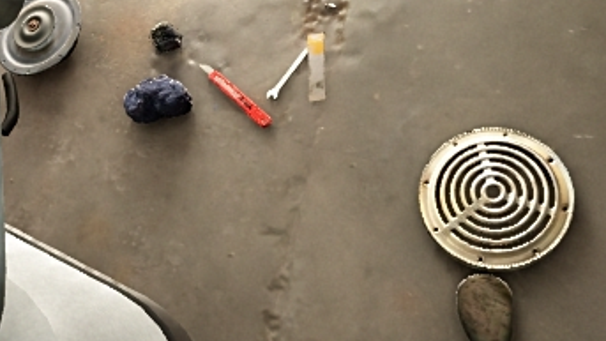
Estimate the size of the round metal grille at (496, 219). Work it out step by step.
Real span ~ 14.9 cm
Edges: (496, 127), (496, 271)
Span in the image = 271 - 127 = 144 px
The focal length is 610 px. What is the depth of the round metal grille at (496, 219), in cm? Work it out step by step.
Depth = focal length * real span / span in the image = 610 * 14.9 / 144 = 63.1 cm
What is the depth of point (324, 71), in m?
0.734
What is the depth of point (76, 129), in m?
0.822
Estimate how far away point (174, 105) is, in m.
0.745
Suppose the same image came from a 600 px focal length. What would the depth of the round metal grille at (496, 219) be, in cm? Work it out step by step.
Depth = focal length * real span / span in the image = 600 * 14.9 / 144 = 62.1 cm
